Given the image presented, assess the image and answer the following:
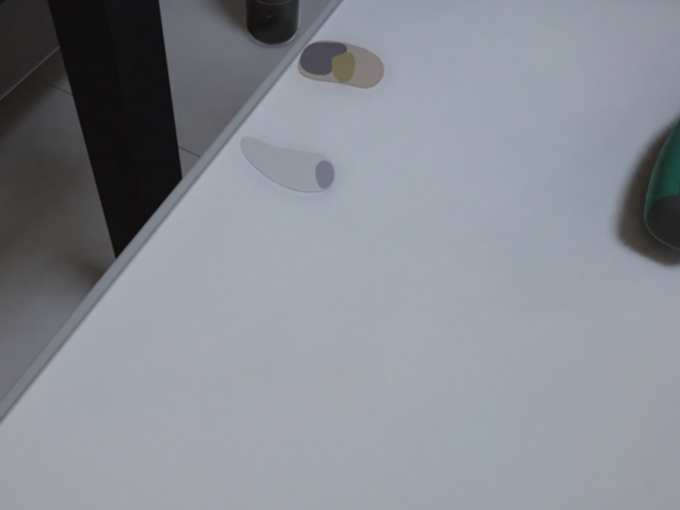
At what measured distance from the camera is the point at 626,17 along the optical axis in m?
0.374

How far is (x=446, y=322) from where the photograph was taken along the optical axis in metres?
0.281

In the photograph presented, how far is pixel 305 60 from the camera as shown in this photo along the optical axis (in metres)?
0.343

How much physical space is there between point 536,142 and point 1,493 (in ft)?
0.726

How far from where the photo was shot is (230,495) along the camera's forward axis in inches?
9.60

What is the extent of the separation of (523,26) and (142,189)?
29.3cm

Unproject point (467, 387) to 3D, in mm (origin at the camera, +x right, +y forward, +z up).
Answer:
(40, 268, -41)

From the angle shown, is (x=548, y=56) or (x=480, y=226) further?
(x=548, y=56)

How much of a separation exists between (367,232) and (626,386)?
0.322ft

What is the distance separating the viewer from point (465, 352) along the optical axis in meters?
0.275

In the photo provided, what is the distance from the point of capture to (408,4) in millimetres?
370

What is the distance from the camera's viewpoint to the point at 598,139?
1.087 feet

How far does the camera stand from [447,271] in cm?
29.2

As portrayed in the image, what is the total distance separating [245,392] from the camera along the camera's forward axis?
0.859 feet

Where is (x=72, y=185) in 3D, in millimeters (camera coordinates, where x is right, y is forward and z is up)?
(-268, 849, 69)

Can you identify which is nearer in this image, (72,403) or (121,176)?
(72,403)

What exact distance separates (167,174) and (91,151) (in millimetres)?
54

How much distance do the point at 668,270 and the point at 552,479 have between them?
0.091 metres

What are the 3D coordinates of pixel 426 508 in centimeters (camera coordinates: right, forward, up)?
(2.5, 24.6, -7.2)

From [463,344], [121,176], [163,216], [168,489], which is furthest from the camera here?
[121,176]

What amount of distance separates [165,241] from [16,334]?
518 mm

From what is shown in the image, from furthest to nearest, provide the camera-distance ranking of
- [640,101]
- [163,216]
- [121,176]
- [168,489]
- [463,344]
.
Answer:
[121,176] → [640,101] → [163,216] → [463,344] → [168,489]
